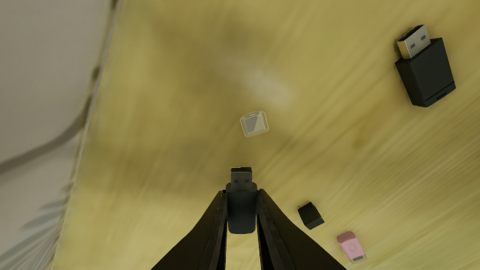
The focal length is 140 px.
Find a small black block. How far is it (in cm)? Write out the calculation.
Location: (310, 213)
Opposite edges: (302, 220), (318, 211)
Apparent span = √((318 − 302)² + (220 − 211)²) = 18 px
Physical span ≈ 1.7 cm
Depth = focal length × physical span ÷ apparent span = 140 × 1.7 ÷ 18 = 13.2 cm
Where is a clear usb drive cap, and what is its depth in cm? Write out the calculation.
Location: (250, 121)
Opposite edges: (242, 127), (266, 119)
Apparent span = √((266 − 242)² + (127 − 119)²) = 25 px
Physical span ≈ 1.8 cm
Depth = focal length × physical span ÷ apparent span = 140 × 1.8 ÷ 25 = 10.1 cm
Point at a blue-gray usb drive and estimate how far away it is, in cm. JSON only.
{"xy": [242, 183], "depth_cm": 8.2}
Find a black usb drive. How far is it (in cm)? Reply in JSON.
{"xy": [430, 80], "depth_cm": 9.2}
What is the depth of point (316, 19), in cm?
8.4
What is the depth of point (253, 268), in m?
0.191
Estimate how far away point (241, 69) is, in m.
0.093
